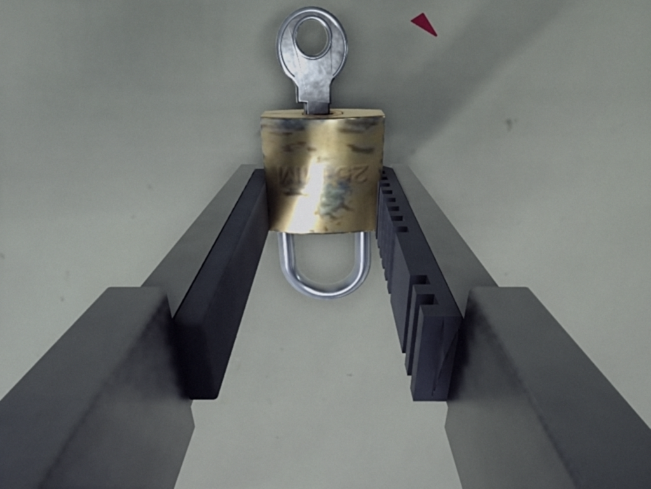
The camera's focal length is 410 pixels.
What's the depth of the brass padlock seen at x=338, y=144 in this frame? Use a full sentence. The camera sees the brass padlock seen at x=338, y=144 at a depth of 78 mm.
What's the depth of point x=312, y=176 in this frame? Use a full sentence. The camera sees point x=312, y=176 at a depth of 80 mm.
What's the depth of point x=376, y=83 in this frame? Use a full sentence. The camera sees point x=376, y=83 at a depth of 104 mm.
